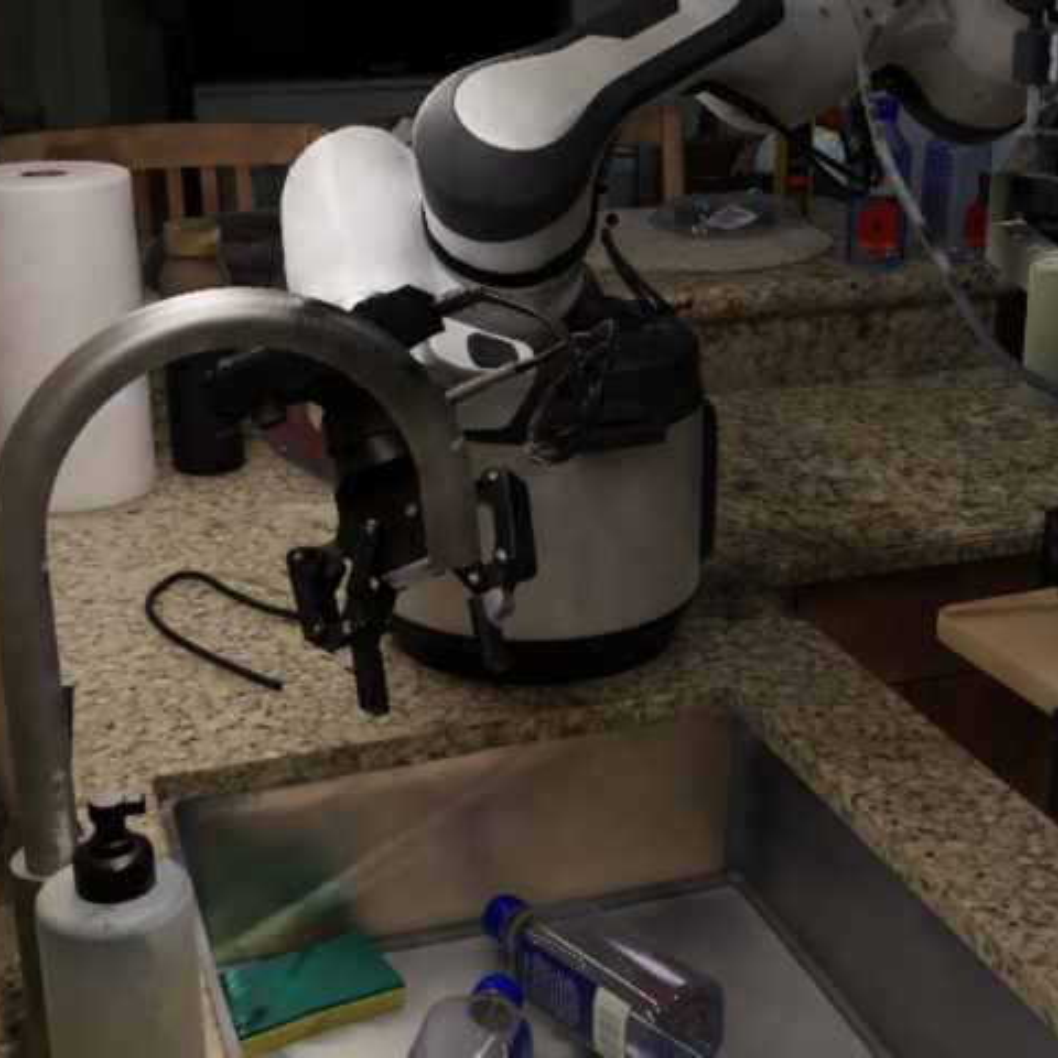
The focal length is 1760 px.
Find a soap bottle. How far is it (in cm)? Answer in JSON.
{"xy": [113, 904], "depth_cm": 64.0}
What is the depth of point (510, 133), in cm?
92.9
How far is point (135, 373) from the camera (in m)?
0.715
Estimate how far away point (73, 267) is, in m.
1.454
